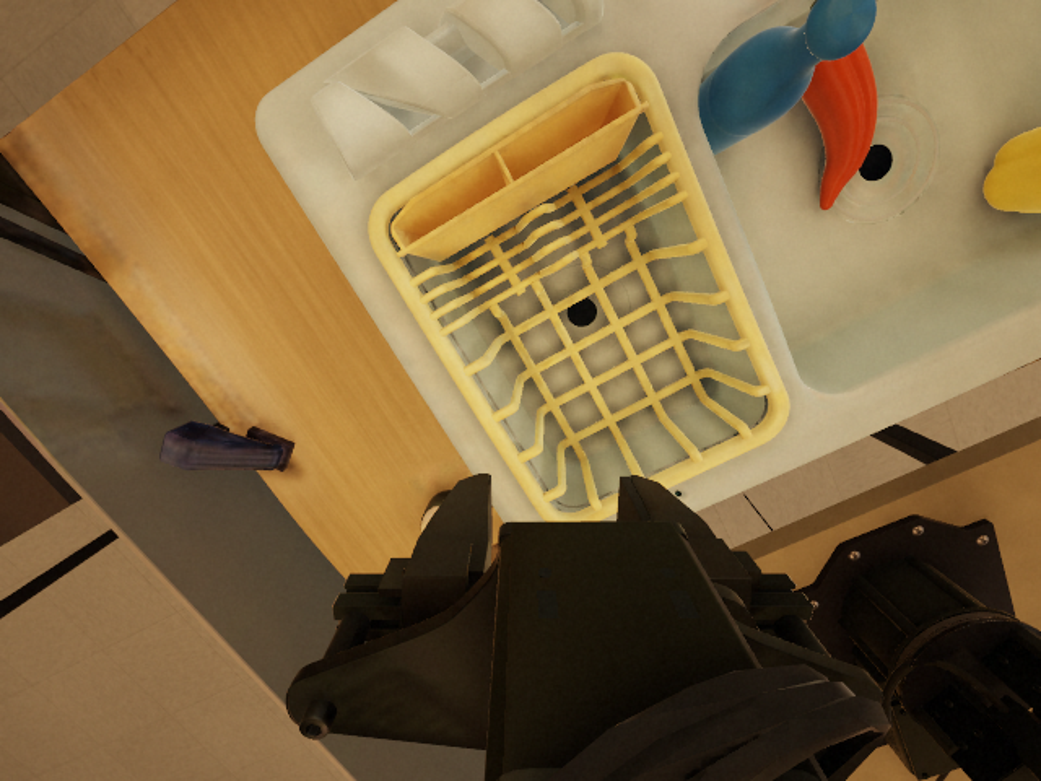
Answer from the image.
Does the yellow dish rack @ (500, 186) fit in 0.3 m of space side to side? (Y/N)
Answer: Y.
